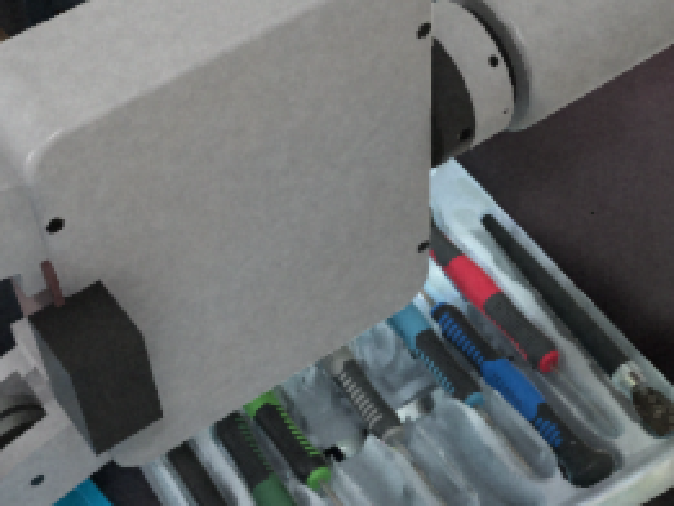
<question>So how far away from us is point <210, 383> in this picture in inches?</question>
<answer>17.7</answer>
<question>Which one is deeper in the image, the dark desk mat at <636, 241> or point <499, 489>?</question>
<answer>dark desk mat at <636, 241></answer>
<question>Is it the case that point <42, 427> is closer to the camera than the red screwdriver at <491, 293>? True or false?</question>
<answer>True.</answer>
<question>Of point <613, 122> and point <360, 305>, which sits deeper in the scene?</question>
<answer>point <613, 122></answer>
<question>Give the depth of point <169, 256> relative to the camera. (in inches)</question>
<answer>15.6</answer>
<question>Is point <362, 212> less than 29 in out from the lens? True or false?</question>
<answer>True.</answer>
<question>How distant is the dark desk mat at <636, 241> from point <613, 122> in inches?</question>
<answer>3.0</answer>
